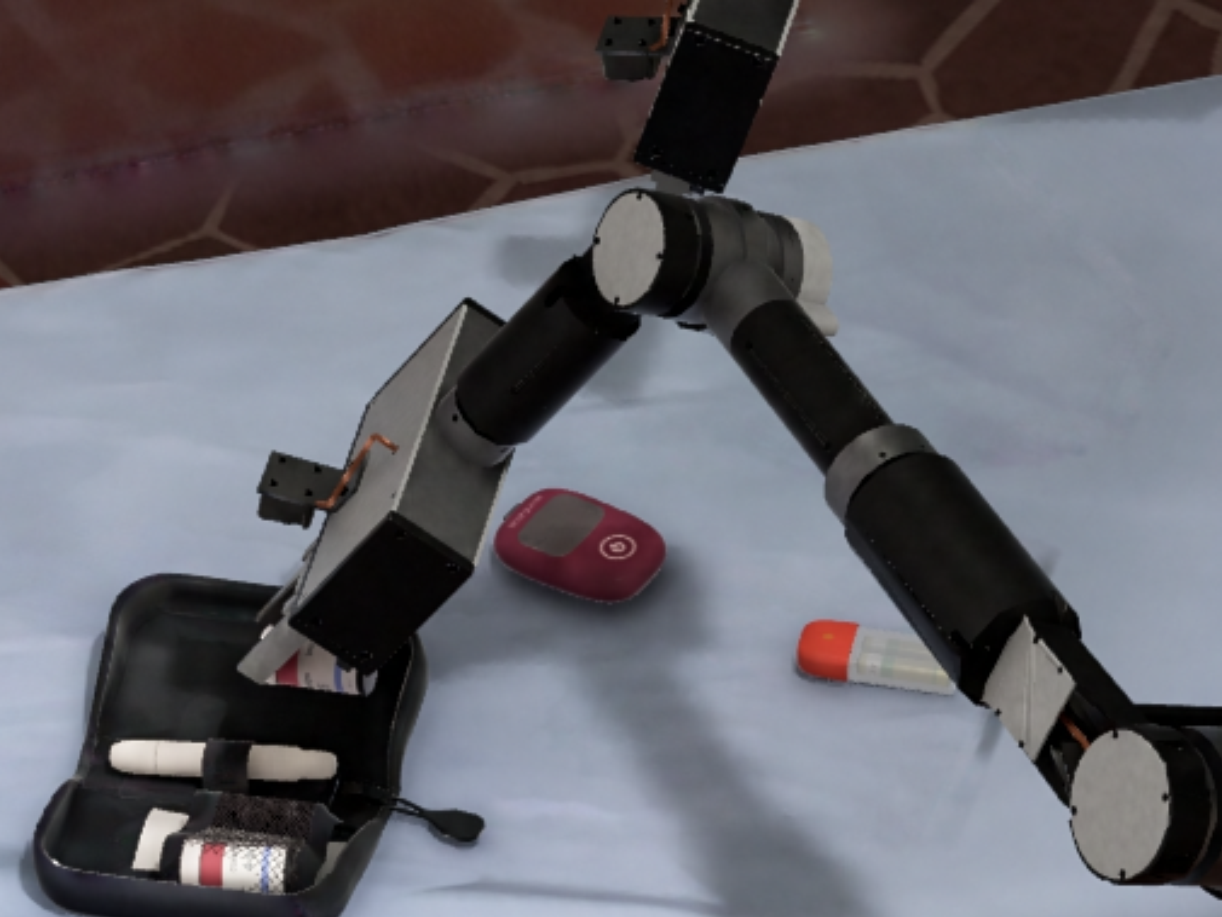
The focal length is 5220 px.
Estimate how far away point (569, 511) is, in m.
2.482
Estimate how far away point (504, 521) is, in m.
2.485
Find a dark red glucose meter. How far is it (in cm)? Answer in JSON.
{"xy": [569, 560], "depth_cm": 245.8}
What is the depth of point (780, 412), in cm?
209.3
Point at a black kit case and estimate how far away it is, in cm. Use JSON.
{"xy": [156, 666], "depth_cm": 244.2}
